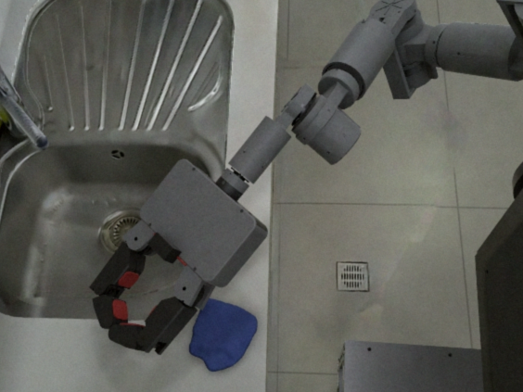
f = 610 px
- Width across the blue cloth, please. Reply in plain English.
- Approximately 10 centimeters.
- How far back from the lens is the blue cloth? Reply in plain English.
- Roughly 101 centimeters.
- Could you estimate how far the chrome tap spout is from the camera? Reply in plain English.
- Roughly 104 centimeters from the viewpoint.
